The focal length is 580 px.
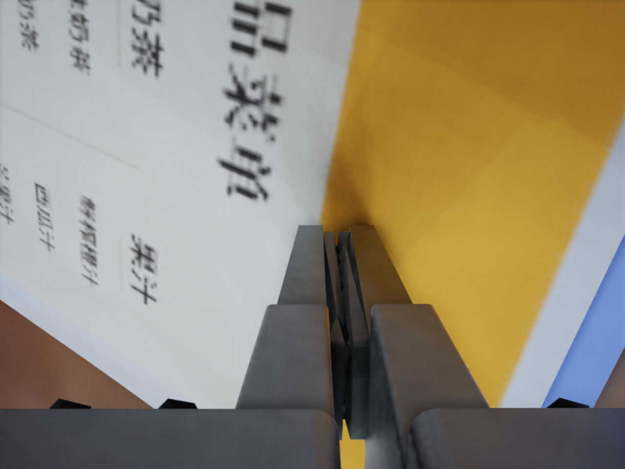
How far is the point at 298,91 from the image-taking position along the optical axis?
0.349 feet

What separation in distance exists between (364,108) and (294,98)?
15mm

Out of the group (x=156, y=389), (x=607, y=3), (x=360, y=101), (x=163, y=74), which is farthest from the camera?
(x=156, y=389)

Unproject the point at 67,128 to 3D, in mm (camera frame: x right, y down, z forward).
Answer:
(-63, -27, 148)

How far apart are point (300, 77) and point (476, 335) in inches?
2.23

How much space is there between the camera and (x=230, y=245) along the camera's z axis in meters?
0.13

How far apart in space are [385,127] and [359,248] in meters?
0.02

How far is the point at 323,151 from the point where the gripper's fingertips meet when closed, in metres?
0.02

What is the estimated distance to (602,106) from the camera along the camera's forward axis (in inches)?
3.18

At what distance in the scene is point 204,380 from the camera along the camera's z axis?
153 mm

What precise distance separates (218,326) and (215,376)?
1.6cm

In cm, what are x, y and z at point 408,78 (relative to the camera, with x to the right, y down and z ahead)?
(1.6, -2.6, 9.4)

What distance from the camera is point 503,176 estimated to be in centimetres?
9.1

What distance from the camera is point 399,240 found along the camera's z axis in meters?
0.11

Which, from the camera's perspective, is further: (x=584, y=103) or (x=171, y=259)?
(x=171, y=259)

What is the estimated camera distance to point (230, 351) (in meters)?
0.14

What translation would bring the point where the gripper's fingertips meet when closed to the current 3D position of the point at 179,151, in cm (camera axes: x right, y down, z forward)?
(-3.4, -2.5, 2.1)

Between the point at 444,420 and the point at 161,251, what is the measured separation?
11.5cm

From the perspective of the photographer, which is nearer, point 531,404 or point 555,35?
point 555,35

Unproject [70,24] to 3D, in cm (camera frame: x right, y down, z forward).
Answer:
(-5.6, -4.9, 13.4)

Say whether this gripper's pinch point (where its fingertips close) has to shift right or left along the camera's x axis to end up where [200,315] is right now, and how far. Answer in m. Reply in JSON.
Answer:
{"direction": "left", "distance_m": 0.032}

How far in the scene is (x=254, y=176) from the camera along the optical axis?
0.12m

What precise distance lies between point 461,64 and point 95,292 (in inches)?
4.91

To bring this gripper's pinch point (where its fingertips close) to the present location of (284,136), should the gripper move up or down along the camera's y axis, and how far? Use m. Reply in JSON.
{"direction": "up", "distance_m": 0.025}

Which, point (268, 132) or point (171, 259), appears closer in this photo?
point (268, 132)

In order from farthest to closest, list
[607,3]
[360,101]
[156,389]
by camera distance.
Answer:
[156,389]
[360,101]
[607,3]

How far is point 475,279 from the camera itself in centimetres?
10.0
